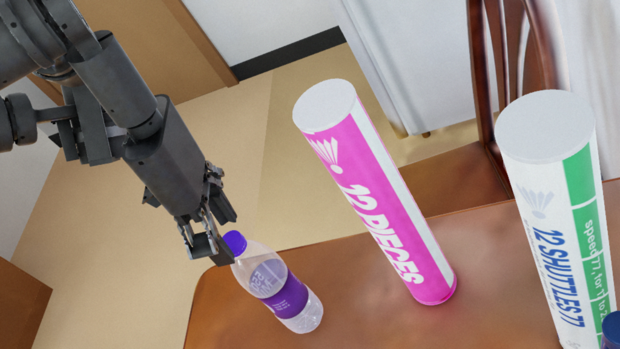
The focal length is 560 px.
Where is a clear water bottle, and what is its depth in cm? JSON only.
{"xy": [295, 312], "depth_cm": 81.3}
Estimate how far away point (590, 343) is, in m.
0.629
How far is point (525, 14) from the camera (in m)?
0.872
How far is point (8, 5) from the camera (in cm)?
44.1
